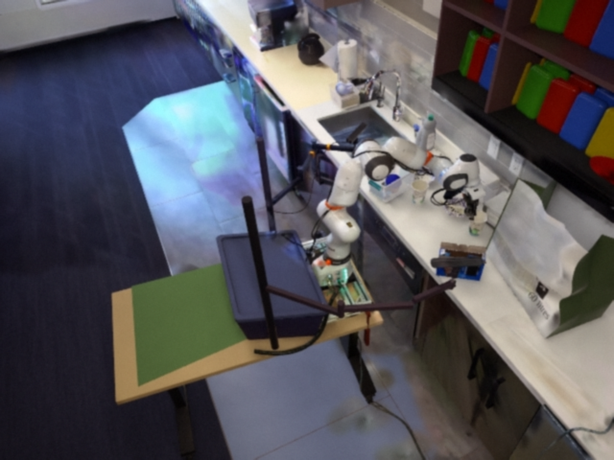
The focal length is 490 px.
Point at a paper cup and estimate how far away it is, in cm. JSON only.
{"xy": [476, 223], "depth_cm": 234.8}
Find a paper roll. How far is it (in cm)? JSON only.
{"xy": [347, 65], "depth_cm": 341.3}
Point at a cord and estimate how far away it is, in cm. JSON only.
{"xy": [276, 353], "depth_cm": 211.9}
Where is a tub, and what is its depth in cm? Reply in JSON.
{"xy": [303, 328], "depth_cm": 212.7}
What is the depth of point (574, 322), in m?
1.995
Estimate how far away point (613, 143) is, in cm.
164.9
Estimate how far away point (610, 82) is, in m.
1.462
